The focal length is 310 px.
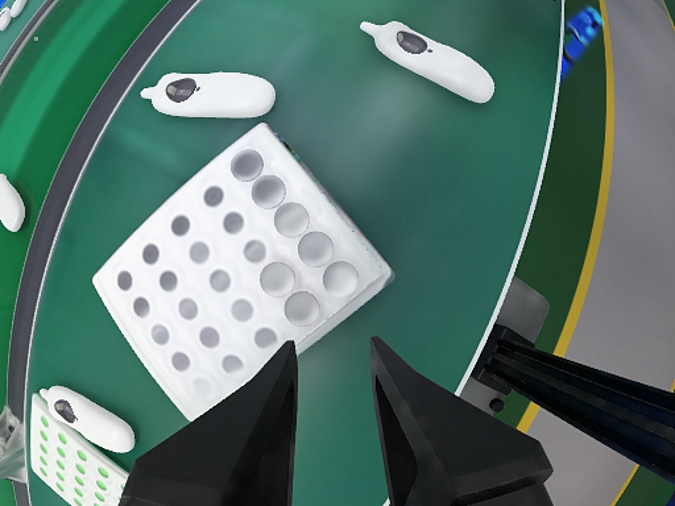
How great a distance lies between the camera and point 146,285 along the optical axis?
0.551 ft

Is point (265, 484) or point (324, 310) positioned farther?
point (324, 310)

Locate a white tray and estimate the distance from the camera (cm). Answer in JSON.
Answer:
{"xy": [208, 274], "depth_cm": 17.0}

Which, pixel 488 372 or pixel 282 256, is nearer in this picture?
pixel 282 256

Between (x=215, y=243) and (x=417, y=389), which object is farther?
(x=215, y=243)

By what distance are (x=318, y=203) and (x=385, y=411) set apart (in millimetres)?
117

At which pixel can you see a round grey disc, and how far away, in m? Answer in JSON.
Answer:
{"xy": [302, 302], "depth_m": 0.169}

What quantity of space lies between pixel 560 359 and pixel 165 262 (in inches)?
24.94

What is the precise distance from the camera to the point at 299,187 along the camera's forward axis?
17.4cm

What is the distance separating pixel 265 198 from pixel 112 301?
0.12 m

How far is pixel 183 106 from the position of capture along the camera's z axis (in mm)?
195

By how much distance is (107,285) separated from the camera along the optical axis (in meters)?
0.17

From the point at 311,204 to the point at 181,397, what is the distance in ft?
0.48

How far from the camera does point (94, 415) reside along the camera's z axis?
17.2 centimetres

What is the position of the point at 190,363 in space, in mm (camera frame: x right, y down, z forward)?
(-89, 67, 167)

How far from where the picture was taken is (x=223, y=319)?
0.555 feet

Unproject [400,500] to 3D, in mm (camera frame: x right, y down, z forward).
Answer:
(19, 74, 72)

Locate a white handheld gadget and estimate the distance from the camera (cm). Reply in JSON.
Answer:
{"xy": [247, 91], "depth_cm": 19.0}

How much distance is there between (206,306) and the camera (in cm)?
16.9

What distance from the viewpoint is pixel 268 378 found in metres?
0.08
